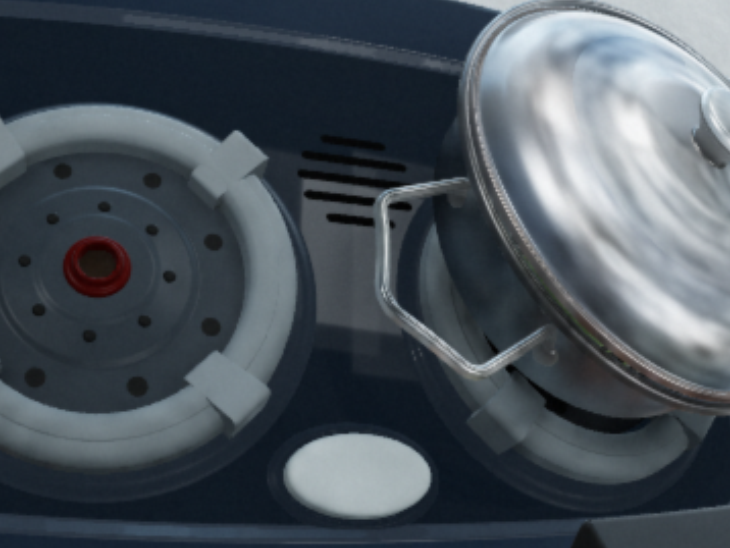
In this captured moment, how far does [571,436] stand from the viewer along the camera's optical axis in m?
0.16

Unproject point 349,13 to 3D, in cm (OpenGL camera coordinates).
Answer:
(-0.3, 7.1, -20.9)

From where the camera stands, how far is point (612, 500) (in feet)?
0.55

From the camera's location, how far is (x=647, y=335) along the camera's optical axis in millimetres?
128

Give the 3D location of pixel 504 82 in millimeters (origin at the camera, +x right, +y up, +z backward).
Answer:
(26, 35, -142)

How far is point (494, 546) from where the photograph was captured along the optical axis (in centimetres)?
15.1

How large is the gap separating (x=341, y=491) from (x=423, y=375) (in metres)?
0.03

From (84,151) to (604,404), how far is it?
121 millimetres

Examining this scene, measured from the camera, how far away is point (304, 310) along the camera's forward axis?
0.530ft

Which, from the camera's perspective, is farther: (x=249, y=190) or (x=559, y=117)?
(x=249, y=190)

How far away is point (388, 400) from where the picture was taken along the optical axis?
160 millimetres

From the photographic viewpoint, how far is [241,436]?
0.14 meters

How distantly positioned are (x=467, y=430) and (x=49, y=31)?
134 mm

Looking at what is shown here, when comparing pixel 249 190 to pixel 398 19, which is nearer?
pixel 249 190

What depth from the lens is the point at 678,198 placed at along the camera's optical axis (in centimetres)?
13.5

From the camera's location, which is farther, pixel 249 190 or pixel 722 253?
pixel 249 190
